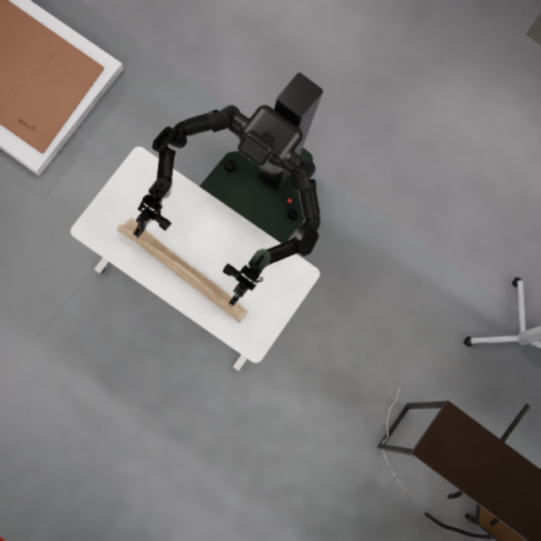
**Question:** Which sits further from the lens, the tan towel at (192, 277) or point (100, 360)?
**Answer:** point (100, 360)

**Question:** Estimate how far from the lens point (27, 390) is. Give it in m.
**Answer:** 4.92 m

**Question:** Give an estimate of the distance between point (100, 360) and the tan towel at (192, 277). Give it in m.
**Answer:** 1.08 m

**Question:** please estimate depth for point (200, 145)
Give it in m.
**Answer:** 5.31 m

